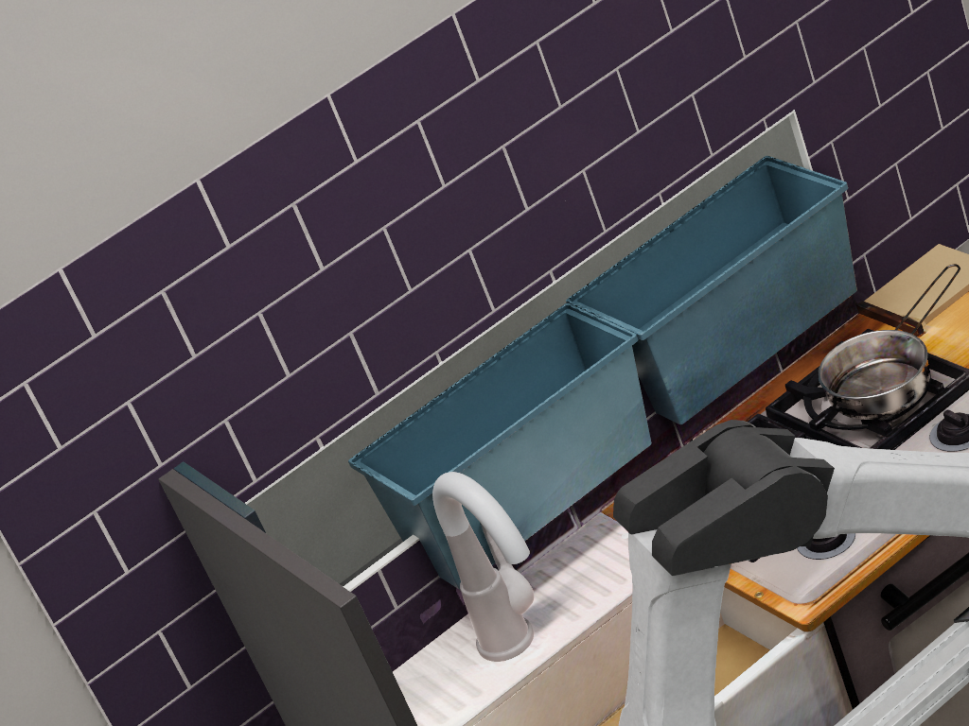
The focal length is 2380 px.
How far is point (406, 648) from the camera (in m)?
2.10
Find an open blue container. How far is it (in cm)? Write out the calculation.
Position in the image: (694, 276)
Edge pixels: (685, 214), (785, 345)
Size in the image = √((785 - 685)² + (345 - 214)²) = 165 px
Physical size ≈ 15.3 cm
Distance = focal length · physical size / size in the image = 2380 · 15.3 / 165 = 220.7 cm
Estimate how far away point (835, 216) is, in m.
2.18
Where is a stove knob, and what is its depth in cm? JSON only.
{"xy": [954, 424], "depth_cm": 209.1}
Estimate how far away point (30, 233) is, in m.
1.78
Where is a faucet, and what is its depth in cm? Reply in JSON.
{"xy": [491, 630], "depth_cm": 204.6}
